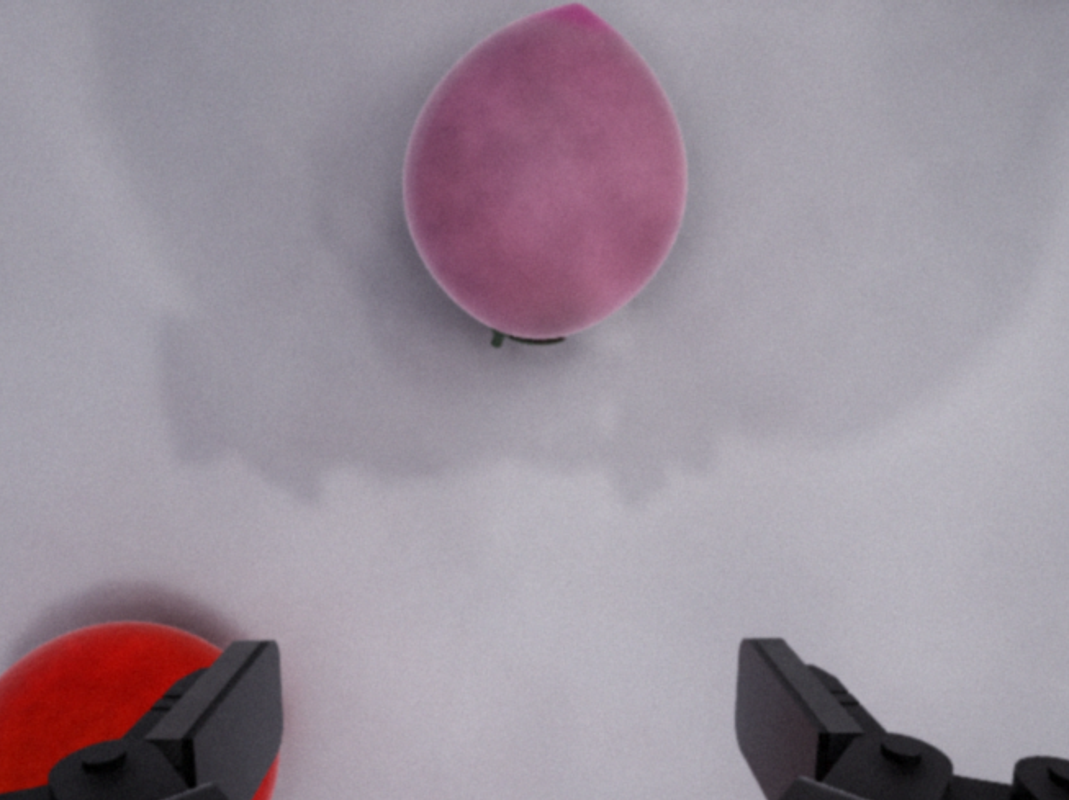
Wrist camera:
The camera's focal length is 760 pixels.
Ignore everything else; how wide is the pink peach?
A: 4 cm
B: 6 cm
B
